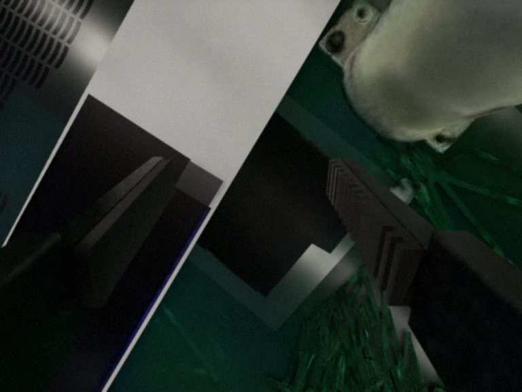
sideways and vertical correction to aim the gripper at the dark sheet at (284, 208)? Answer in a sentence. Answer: Move the gripper 1.9 cm to the right and 4.9 cm down.
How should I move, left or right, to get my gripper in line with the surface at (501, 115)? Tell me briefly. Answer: For the surface at (501, 115), it's right.
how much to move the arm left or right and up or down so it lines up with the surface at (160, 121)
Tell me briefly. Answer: Jog 5.8 cm to the left and 0.2 cm up.
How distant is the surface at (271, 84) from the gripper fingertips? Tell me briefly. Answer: It's 10.4 cm.
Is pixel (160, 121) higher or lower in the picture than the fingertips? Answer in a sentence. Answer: In the picture, pixel (160, 121) appears higher than the fingertips.
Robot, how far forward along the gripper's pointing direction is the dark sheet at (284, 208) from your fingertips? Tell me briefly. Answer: 7.5 cm ahead.
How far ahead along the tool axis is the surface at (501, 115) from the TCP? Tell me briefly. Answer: That'd be 8.9 cm.
